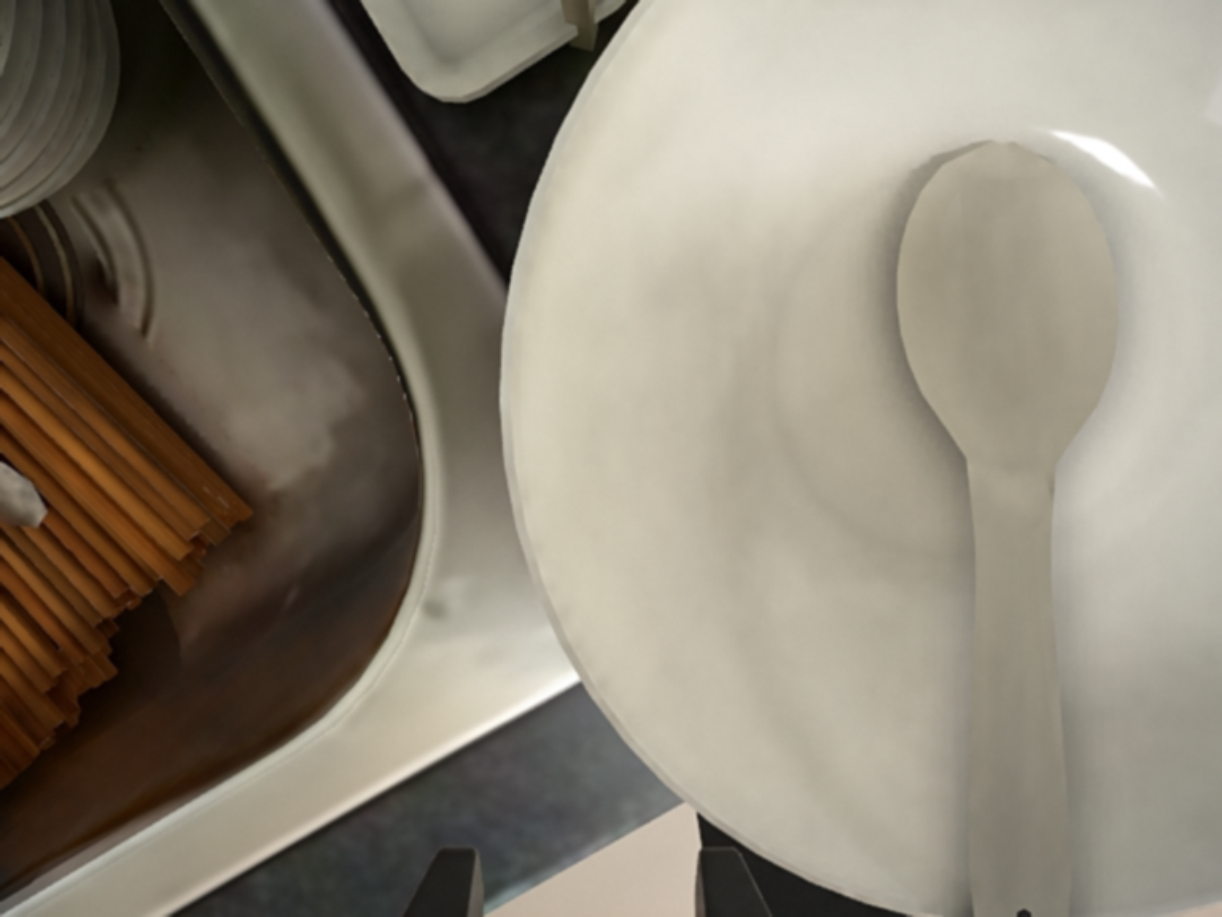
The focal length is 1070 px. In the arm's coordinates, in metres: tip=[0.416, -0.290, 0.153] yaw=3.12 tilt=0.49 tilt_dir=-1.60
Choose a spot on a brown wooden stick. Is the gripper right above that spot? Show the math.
Brown wooden stick: pixel (132, 529)
Where the gripper would land: (600, 536)
Gap right in the image ≈ -0.157 m
Gap up in the image ≈ -0.026 m
Image right, in the arm's axes = (cos(yaw), sin(yaw)) = (cos(3.12), sin(3.12)) = (-1.000, 0.022)
Image up, in the arm's axes = (-sin(yaw), cos(yaw)) = (-0.022, -1.000)
Move = gap right × image right + gap up × image up = -0.157 × (-1.000, 0.022) + (-0.026) × (-0.022, -1.000) = (0.158, 0.023) m
Target = tip + move = (0.416, -0.290) + (0.158, 0.023) = (0.574, -0.267) m
Length of the move = √(0.158² + 0.023²) = 0.160 m
Lined up (within 0.02 m)? 0.160 ≥ 0.02, so no
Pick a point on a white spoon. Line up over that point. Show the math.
White spoon: pixel (1031, 323)
Where the gripper would land: (600, 536)
Gap right in the image ≈ 0.073 m
Gap up in the image ≈ 0.053 m
Image right, in the arm's axes = (cos(yaw), sin(yaw)) = (cos(3.12), sin(3.12)) = (-1.000, 0.022)
Image up, in the arm's axes = (-sin(yaw), cos(yaw)) = (-0.022, -1.000)
Move = gap right × image right + gap up × image up = 0.073 × (-1.000, 0.022) + 0.053 × (-0.022, -1.000) = (-0.074, -0.051) m
Target = tip + move = (0.416, -0.290) + (-0.074, -0.051) = (0.342, -0.341) m
Length of the move = √((-0.074)² + (-0.051)²) = 0.090 m
Lined up before the move (within 0.02 m)? 0.090 ≥ 0.02, so no
